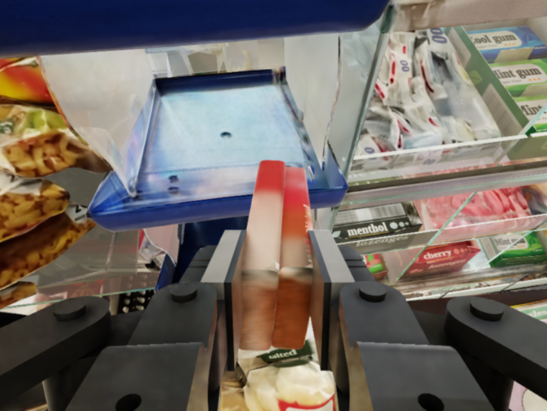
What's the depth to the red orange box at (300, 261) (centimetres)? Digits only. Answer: 9.4
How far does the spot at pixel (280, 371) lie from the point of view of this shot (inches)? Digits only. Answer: 15.9
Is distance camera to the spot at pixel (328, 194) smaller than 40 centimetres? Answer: yes
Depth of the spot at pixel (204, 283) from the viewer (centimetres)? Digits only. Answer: 7.0
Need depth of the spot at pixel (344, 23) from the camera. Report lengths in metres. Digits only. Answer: 0.140
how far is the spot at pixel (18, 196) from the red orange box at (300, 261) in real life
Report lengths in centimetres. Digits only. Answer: 20.9
